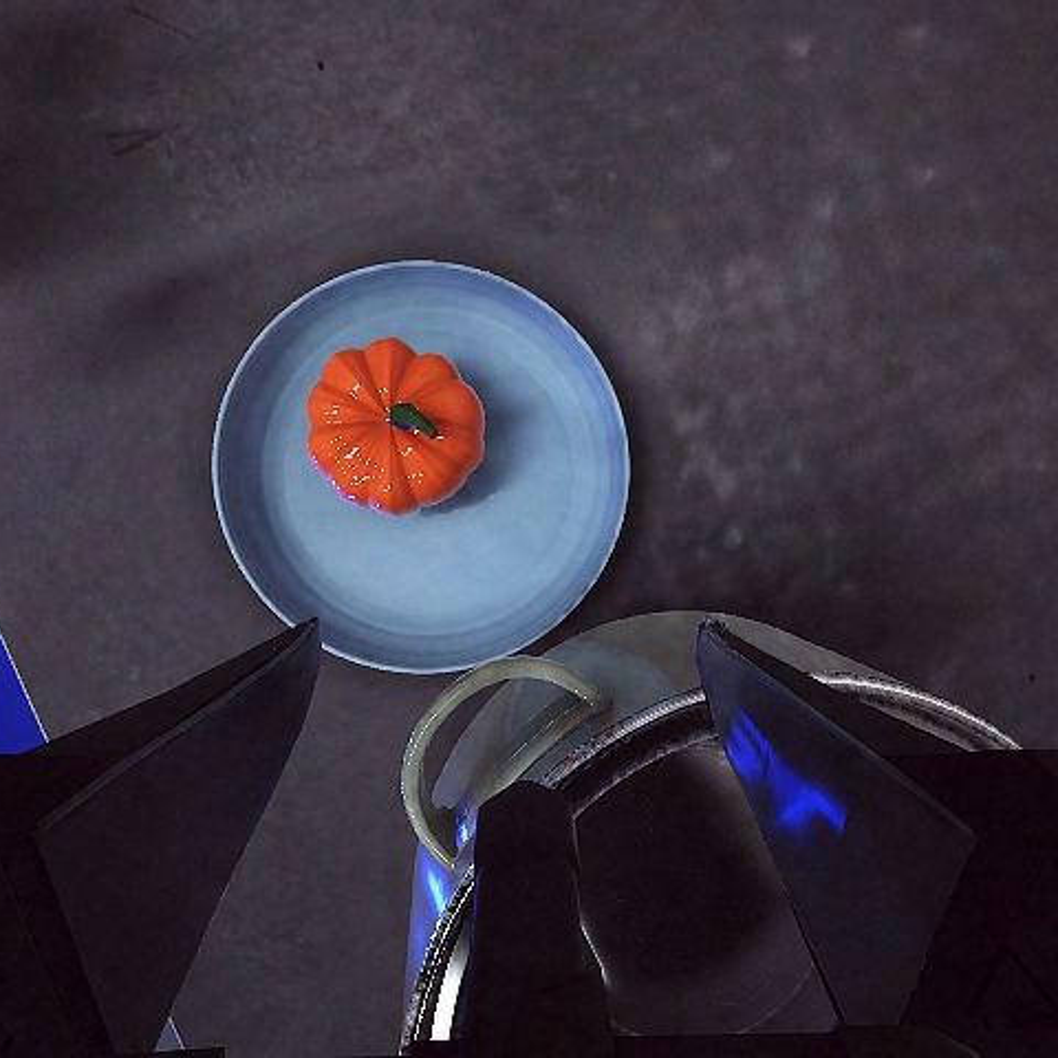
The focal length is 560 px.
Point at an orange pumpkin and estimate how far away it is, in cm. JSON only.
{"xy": [362, 441], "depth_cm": 23.1}
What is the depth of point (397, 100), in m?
0.29
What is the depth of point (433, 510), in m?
0.29
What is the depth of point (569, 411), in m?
0.29
